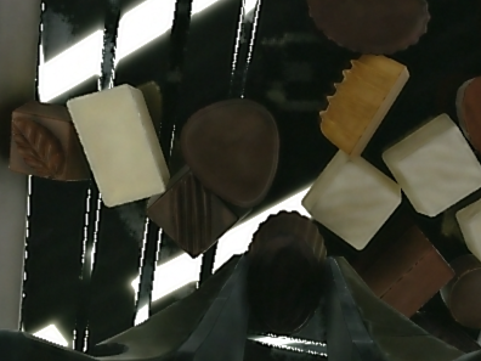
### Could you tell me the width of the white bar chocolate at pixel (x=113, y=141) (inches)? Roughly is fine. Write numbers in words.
One inch

